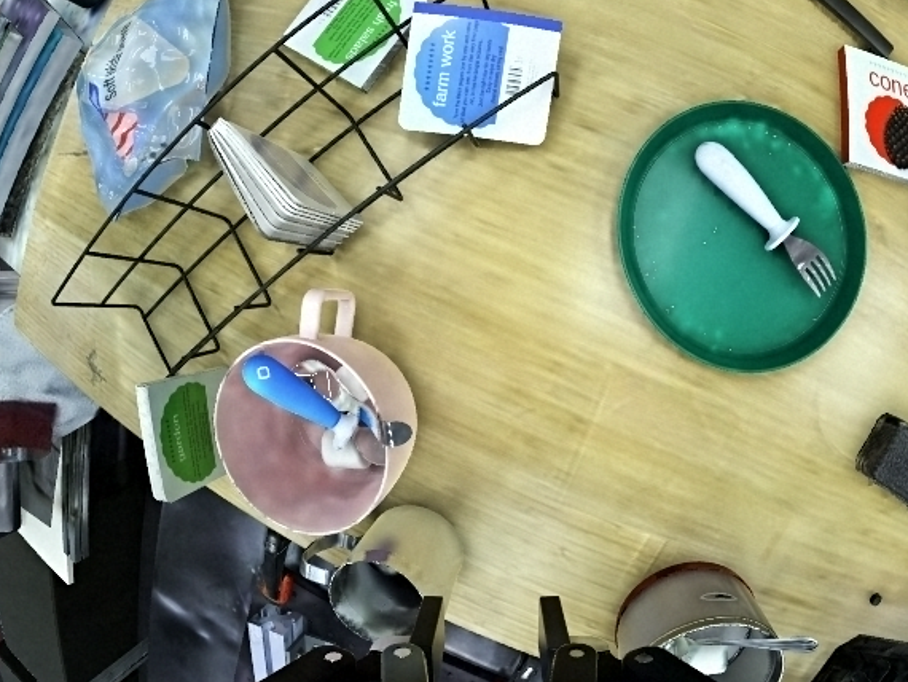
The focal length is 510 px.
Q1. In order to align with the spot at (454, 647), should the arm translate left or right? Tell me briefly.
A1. Left!

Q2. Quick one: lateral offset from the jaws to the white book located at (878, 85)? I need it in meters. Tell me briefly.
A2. Roughly 0.298 m right.

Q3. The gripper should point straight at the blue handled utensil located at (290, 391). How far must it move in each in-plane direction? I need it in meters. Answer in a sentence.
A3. Go 0.126 m left and 0.075 m up.

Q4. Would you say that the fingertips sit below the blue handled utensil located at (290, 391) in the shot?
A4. Yes.

